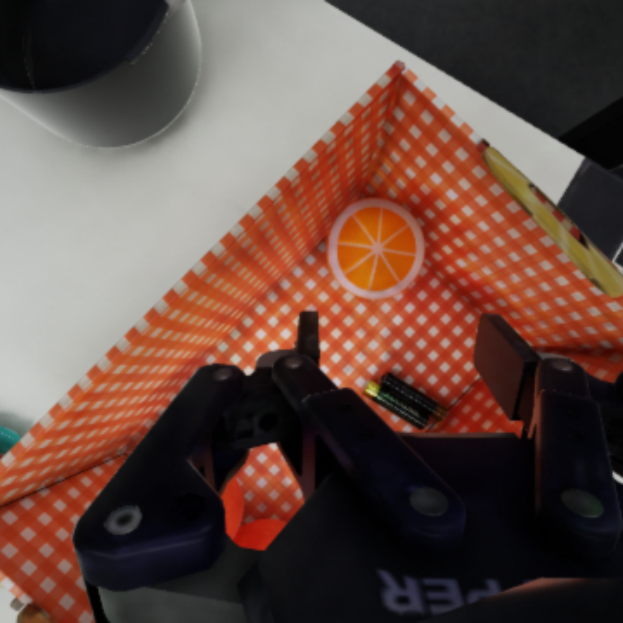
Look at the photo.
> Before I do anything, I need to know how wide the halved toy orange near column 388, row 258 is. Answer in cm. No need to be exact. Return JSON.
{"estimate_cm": 5}
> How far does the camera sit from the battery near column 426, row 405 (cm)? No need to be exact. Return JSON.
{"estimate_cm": 27}
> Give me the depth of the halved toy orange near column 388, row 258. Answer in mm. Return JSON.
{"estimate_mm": 240}
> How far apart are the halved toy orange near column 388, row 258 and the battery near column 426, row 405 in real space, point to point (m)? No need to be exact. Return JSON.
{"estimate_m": 0.10}
